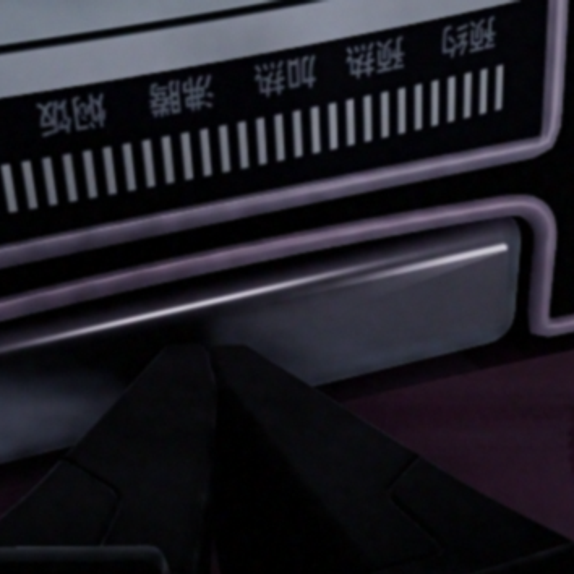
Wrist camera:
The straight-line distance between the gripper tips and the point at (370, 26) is 4 centimetres.
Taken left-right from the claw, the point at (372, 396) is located 2 centimetres to the right.
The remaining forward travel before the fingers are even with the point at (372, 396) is 1 centimetre.
